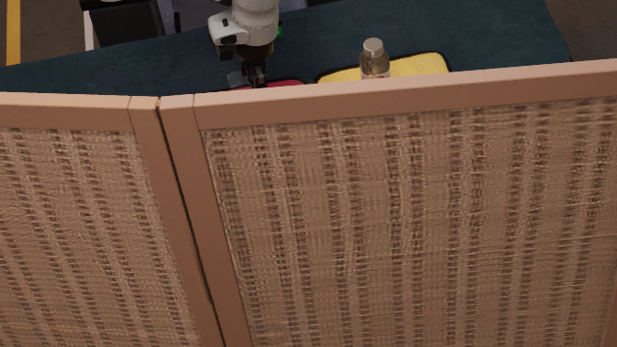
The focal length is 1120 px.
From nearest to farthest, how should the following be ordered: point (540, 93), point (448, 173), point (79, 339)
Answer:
point (540, 93)
point (448, 173)
point (79, 339)

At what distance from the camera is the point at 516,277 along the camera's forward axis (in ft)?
4.139

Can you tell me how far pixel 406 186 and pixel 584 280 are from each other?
28.1cm

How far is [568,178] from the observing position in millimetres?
1125

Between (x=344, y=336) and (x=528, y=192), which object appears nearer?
(x=528, y=192)

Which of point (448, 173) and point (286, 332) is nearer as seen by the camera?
point (448, 173)

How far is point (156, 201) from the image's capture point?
1141mm

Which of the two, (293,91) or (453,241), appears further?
(453,241)

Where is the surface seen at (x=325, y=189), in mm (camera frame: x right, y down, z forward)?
(17, 16, 1127)

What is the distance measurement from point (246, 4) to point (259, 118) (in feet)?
3.513

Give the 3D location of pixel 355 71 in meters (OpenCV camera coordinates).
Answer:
(0.100, -0.216, 2.388)

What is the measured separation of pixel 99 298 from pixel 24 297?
92 millimetres

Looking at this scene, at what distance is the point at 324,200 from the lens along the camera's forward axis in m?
1.141

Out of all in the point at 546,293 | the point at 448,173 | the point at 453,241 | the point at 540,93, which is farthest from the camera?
the point at 546,293

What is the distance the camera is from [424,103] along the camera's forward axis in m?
1.022

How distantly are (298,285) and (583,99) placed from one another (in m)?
0.399

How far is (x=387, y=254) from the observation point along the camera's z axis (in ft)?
3.995

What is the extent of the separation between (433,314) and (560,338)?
173 millimetres

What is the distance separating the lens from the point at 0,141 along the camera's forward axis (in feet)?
3.601

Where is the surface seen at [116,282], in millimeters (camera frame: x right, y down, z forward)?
(-215, 122, 1274)

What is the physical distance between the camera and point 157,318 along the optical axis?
4.345 feet

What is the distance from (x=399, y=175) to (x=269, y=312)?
0.280 metres

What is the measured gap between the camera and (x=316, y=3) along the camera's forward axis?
104.89 inches
